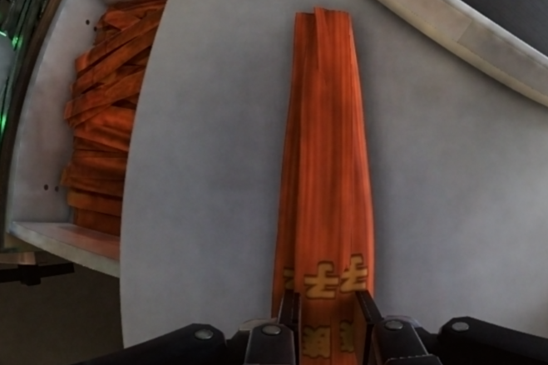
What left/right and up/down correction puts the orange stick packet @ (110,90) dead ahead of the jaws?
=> The move is 0.238 m left and 0.145 m up.
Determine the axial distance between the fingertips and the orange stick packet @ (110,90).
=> The orange stick packet @ (110,90): 0.164 m.
